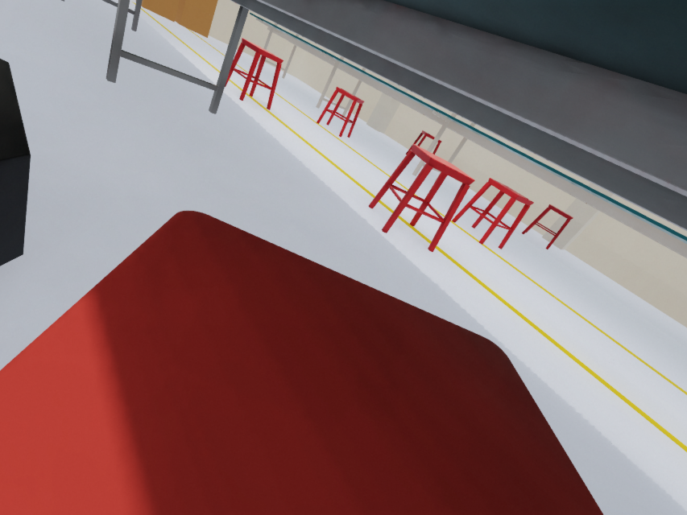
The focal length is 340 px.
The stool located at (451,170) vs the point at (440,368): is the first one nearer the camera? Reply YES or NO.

NO

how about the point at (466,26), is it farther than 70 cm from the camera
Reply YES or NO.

NO

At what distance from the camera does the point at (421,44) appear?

57.9 cm

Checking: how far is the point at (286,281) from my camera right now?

23.6 cm

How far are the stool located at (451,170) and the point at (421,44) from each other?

132.1 cm

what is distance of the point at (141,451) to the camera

11.1 cm

